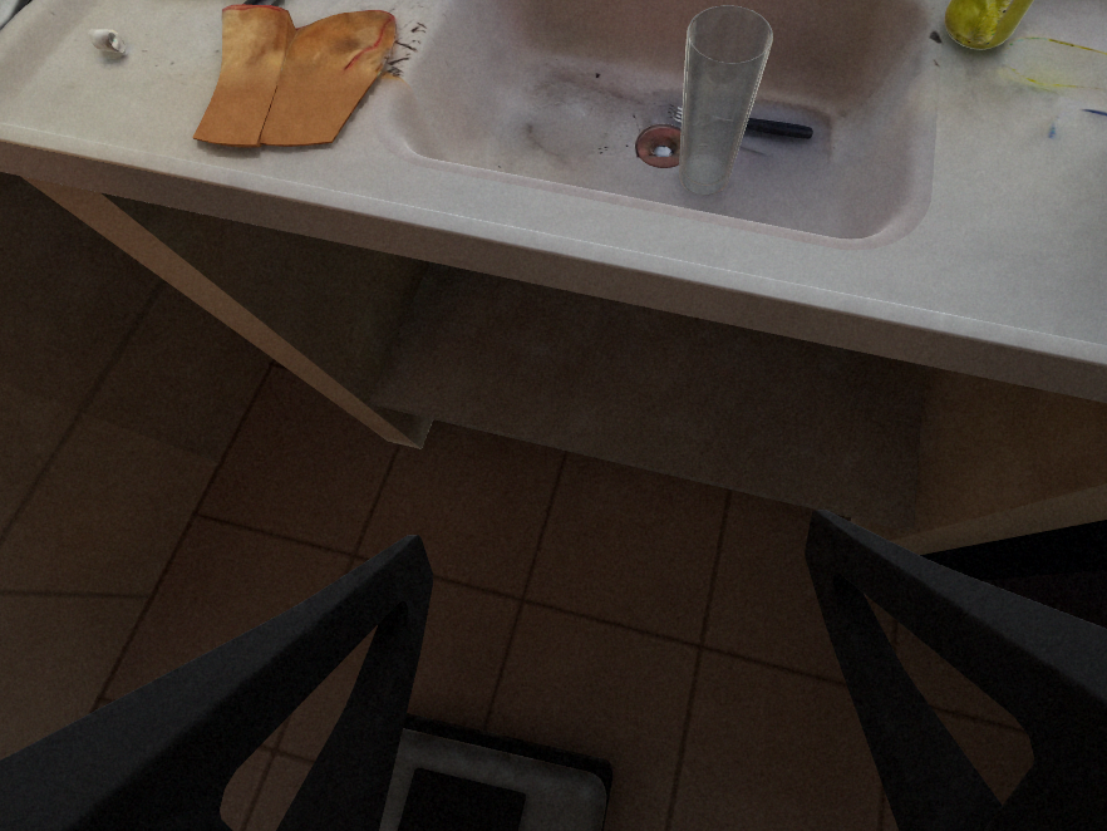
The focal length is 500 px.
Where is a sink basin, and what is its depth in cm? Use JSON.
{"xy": [522, 59], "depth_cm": 57.8}
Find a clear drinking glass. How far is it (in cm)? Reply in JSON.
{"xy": [724, 91], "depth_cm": 40.6}
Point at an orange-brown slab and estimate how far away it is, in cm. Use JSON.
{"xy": [319, 67], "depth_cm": 43.0}
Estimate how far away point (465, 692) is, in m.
1.085
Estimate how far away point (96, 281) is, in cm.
91.2
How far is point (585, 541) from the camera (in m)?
1.185
